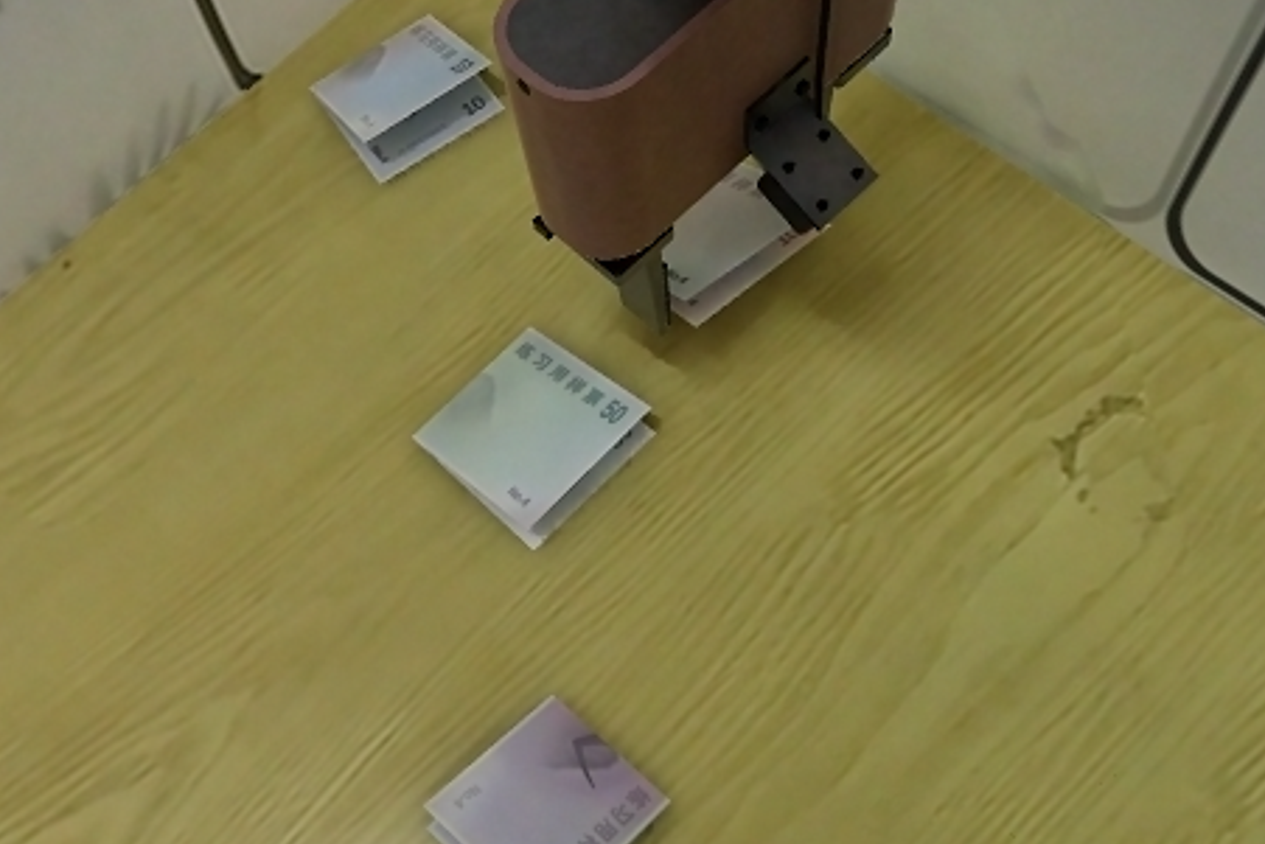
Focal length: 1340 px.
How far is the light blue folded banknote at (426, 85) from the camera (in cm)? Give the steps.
True size: about 7.1 cm
Edges: (345, 135), (479, 53)
Size in the image = sqrt((479 - 345)^2 + (135 - 53)^2) = 157 px
Depth = focal length * true size / size in the image = 1340 * 7.1 / 157 = 60.6 cm
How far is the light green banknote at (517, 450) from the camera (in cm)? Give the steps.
True size: about 7.0 cm
Edges: (474, 494), (597, 371)
Size in the image = sqrt((597 - 474)^2 + (494 - 371)^2) = 174 px
Depth = focal length * true size / size in the image = 1340 * 7.0 / 174 = 53.9 cm
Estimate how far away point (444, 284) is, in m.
0.574
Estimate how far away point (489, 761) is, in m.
0.476
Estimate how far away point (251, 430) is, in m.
0.561
